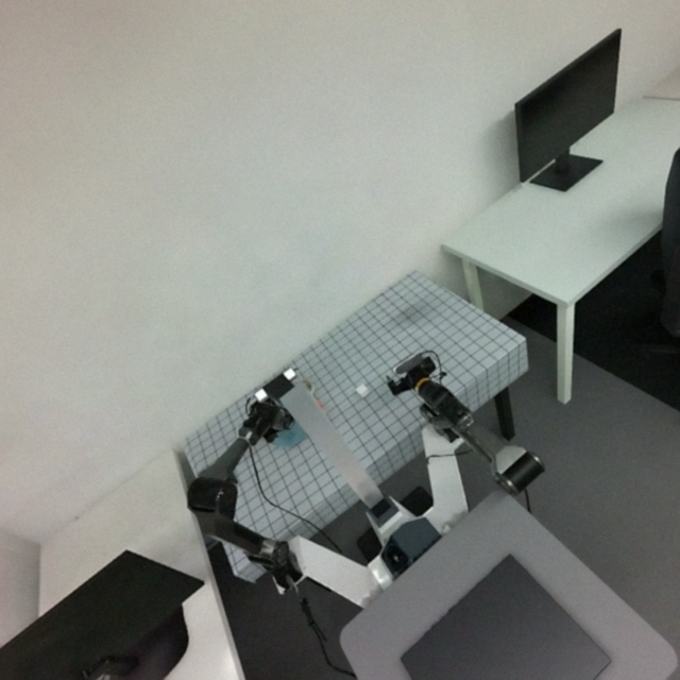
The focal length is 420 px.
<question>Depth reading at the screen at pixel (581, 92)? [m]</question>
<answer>1.58</answer>
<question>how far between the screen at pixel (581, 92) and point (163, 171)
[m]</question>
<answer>1.53</answer>
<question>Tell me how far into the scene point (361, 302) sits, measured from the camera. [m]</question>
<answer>1.78</answer>
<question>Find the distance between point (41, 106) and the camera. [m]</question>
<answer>0.97</answer>
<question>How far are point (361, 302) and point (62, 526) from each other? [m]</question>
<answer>1.45</answer>
